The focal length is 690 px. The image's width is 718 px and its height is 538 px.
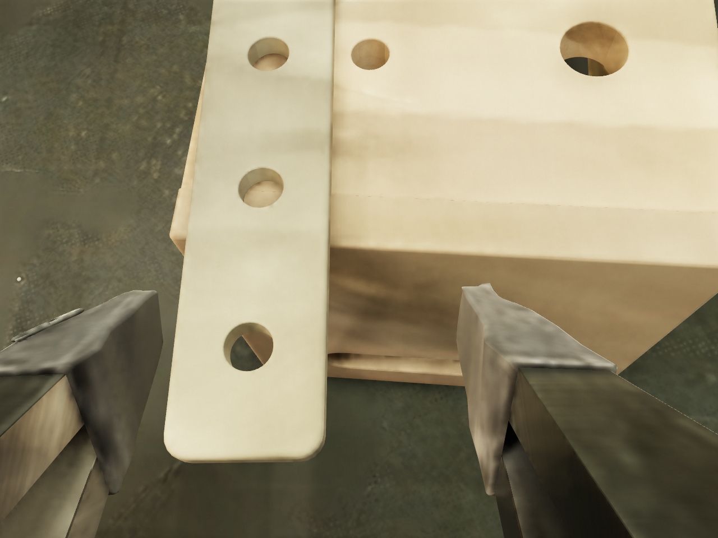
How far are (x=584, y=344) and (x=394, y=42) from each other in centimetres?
10.2

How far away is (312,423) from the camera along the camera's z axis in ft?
0.425

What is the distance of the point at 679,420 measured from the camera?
6.8 cm

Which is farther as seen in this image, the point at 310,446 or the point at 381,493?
the point at 381,493

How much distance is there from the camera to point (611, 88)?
16.2cm

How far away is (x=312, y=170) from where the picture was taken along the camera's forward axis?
0.150 meters

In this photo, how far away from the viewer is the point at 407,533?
0.808 feet

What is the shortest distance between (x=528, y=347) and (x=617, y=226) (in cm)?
7.7

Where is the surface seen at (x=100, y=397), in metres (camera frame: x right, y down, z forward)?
(-0.033, 0.016, 0.088)

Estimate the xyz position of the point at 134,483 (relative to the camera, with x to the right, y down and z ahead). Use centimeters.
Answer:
(-8.4, 8.0, 25.8)

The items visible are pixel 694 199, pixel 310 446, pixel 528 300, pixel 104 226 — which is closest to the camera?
pixel 310 446

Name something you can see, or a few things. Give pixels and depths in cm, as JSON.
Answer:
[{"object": "whitish strip", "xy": [226, 260], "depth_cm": 14.3}]

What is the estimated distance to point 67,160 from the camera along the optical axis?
0.315 meters

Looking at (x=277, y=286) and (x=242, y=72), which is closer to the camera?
(x=277, y=286)

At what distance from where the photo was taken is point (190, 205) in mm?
149

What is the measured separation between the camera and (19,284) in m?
0.293

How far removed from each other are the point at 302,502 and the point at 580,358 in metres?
0.193

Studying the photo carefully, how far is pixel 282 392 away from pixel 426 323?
2.85 inches
